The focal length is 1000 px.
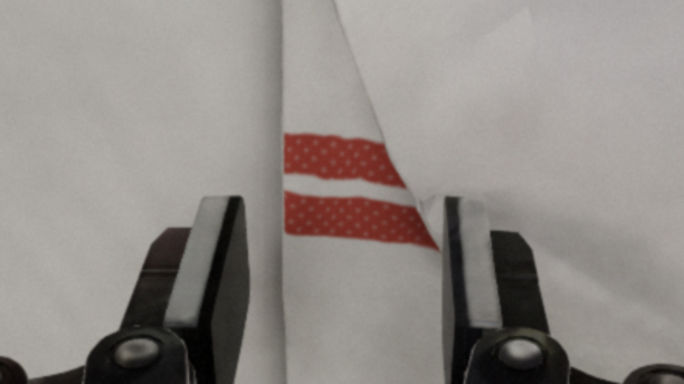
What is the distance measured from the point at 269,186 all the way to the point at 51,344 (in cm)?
7.0

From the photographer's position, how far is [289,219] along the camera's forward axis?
21.6 cm

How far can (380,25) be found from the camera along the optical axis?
0.631 feet

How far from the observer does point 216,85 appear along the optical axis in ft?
0.694

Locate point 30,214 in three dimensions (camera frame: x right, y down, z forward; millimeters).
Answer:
(-70, 5, 228)

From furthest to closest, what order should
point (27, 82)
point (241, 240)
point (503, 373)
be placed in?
point (27, 82) → point (241, 240) → point (503, 373)

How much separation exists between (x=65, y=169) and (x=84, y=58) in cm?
2.7

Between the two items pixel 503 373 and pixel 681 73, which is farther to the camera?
pixel 681 73

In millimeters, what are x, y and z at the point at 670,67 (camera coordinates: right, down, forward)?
(65, -25, 196)

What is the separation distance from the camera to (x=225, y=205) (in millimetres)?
160

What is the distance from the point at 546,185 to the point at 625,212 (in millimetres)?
18

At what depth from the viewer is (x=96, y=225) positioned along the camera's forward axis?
229 mm

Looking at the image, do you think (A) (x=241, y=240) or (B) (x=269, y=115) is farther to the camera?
(B) (x=269, y=115)

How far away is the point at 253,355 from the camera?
0.808ft

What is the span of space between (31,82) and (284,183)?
57 millimetres

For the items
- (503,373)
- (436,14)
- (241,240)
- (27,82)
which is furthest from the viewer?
(27,82)

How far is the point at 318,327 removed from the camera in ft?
0.758

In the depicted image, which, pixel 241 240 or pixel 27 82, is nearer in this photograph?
pixel 241 240

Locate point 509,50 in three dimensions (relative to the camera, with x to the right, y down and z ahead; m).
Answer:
(0.033, -0.028, 0.194)

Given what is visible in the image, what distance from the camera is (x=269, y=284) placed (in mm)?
236

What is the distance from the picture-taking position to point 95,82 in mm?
212

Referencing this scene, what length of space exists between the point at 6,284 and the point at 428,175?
0.104 m

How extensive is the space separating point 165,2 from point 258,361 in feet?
0.304
